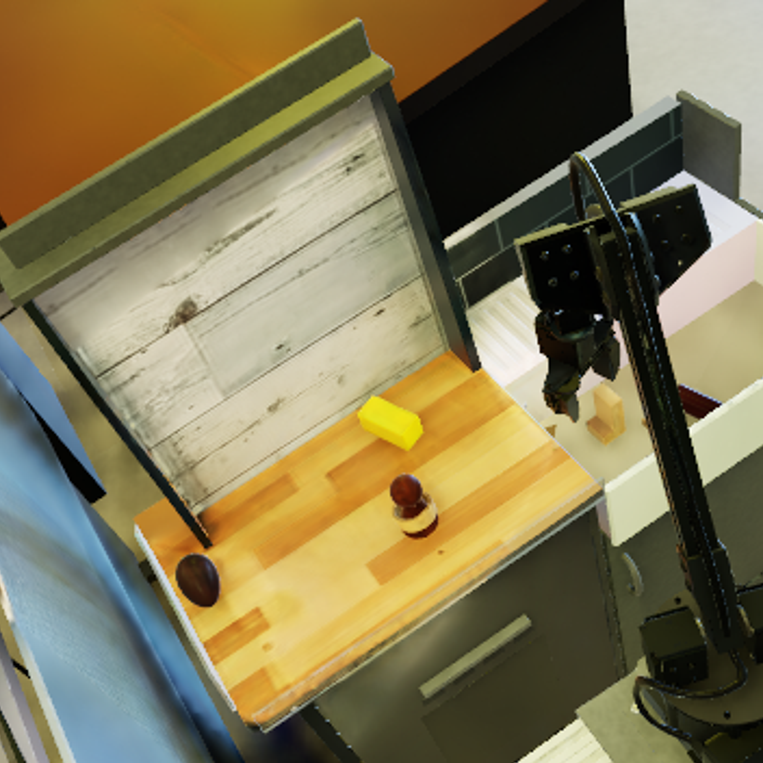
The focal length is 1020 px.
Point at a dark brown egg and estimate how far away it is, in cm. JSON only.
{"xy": [189, 575], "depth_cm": 98.0}
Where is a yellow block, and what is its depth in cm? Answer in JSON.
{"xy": [382, 423], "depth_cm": 103.9}
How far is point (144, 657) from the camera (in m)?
1.059
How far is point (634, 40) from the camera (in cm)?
221.0
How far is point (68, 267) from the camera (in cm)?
78.3
